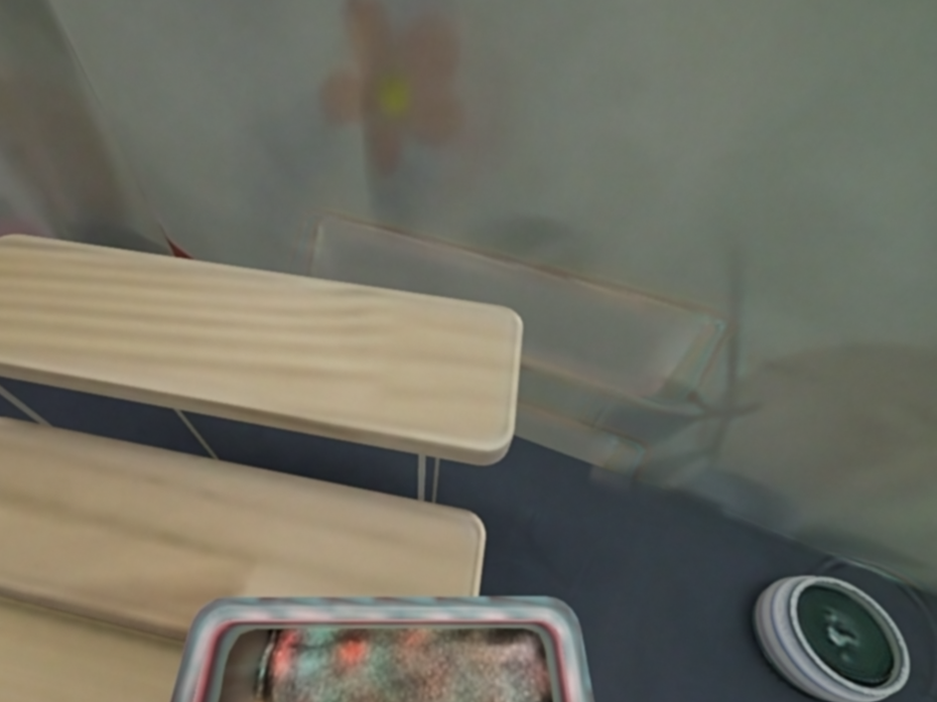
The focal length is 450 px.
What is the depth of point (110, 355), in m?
0.135
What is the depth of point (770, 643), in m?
0.256
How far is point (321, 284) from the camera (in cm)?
15.6
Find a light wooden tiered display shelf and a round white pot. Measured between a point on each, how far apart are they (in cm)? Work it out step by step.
Light wooden tiered display shelf: pixel (133, 526), depth ≈ 15.2 cm
Round white pot: pixel (793, 635), depth ≈ 24.5 cm
Gap in the image plane ≈ 31.6 cm
Depth gap = 24.5 - 15.2 = 9.3 cm
Total distance = √(gap in the image plane² + depth gap²) = √(31.6² + 9.3²) = 32.9 cm
